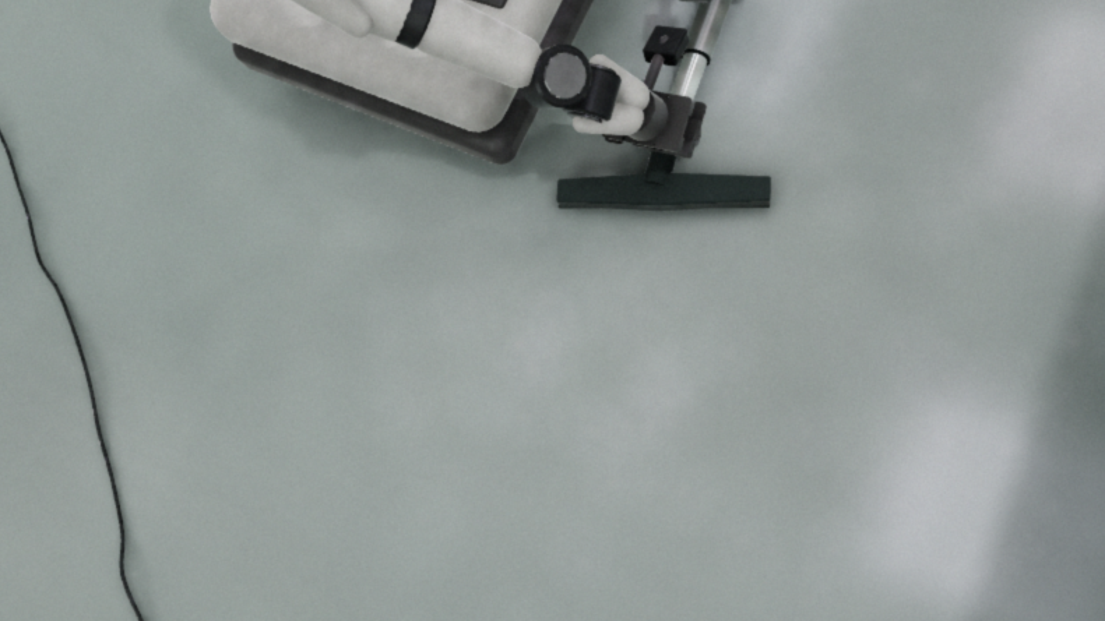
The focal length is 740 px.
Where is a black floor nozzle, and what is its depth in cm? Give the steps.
Pixel: (704, 191)
Opposite edges: (557, 180), (770, 180)
Apparent size = 770 - 557 = 213 px
Real size ≈ 27.3 cm
Distance = focal length * real size / apparent size = 740 * 27.3 / 213 = 94.8 cm
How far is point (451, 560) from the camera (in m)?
0.971
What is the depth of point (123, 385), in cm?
117.3
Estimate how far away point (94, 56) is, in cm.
134.4
